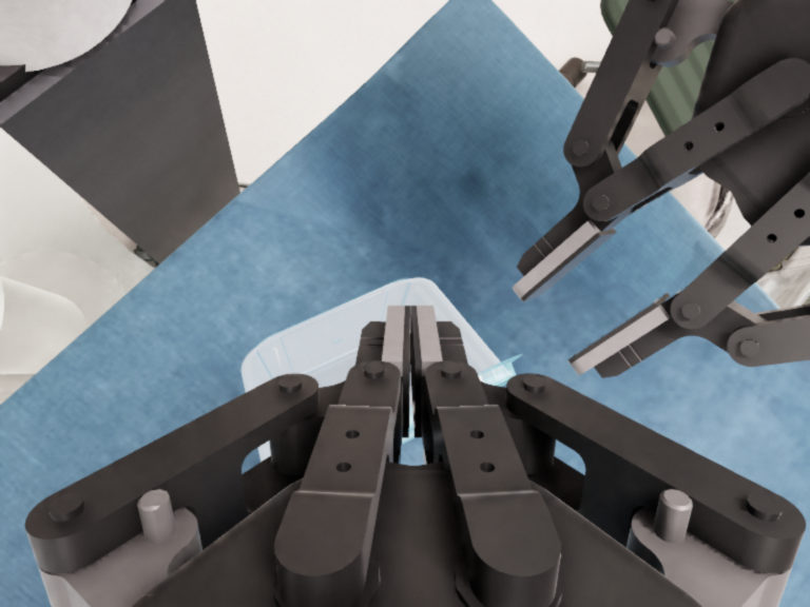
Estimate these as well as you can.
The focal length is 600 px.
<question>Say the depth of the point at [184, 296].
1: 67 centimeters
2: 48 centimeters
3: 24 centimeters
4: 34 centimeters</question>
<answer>4</answer>
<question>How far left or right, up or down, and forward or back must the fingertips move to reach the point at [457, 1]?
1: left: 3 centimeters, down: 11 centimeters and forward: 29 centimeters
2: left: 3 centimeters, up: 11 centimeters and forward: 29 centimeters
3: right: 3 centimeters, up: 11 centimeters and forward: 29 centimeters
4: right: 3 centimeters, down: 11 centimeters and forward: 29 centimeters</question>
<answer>3</answer>
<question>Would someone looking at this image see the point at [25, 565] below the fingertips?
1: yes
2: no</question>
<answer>1</answer>
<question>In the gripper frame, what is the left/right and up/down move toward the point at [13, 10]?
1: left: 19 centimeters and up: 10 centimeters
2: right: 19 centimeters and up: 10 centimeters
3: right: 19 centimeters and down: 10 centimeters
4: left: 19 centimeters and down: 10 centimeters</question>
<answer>1</answer>
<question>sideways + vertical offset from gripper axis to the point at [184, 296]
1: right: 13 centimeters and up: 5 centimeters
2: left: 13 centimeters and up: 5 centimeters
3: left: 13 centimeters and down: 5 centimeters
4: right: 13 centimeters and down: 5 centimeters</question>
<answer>3</answer>
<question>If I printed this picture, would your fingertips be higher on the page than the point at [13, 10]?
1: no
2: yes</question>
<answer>1</answer>
